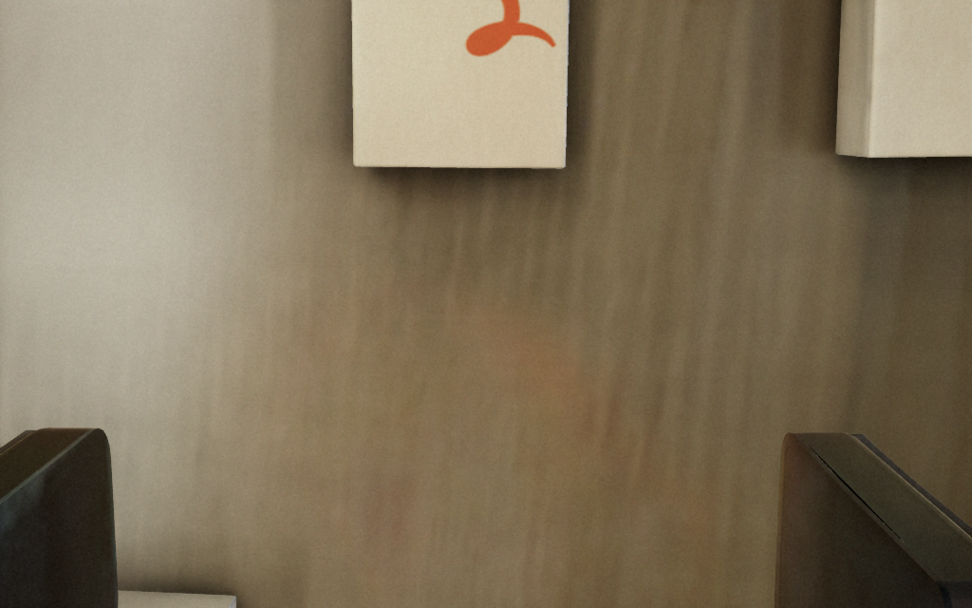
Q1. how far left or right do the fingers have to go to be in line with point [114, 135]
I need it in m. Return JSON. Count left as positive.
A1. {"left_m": 0.051}

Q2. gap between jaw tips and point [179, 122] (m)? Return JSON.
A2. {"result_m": 0.080}

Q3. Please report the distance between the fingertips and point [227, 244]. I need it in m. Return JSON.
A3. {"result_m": 0.069}

